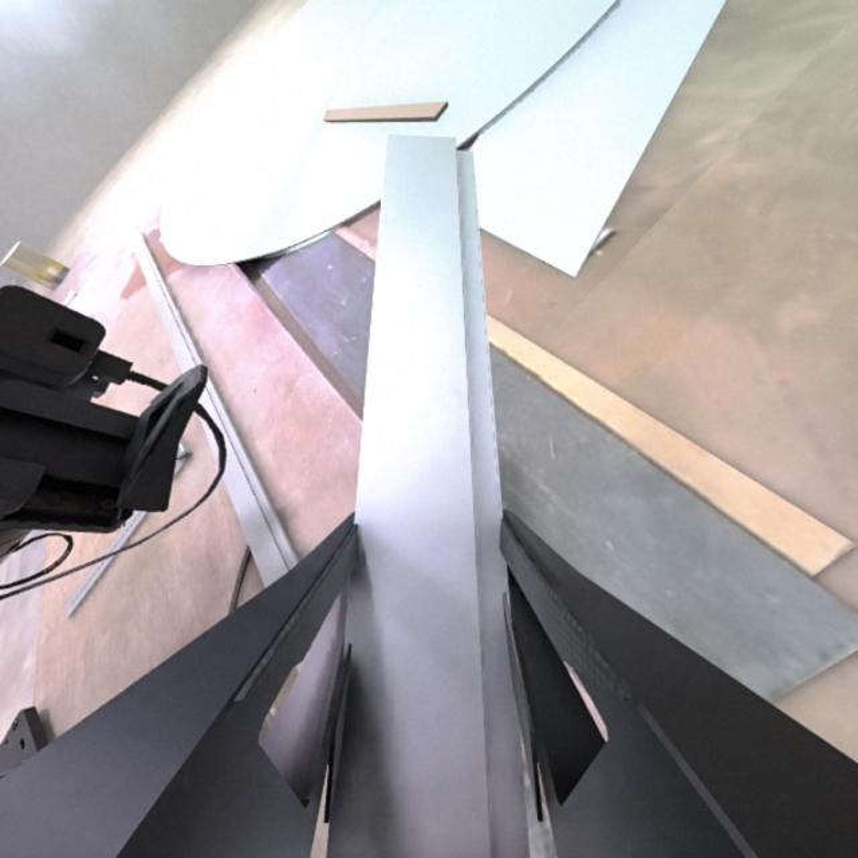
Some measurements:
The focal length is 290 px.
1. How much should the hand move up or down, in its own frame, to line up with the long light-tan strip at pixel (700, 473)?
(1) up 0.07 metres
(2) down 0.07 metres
(2)
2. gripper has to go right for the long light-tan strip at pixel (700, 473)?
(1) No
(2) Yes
(2)
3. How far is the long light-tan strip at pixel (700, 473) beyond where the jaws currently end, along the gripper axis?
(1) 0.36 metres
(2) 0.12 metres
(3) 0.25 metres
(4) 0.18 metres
(2)
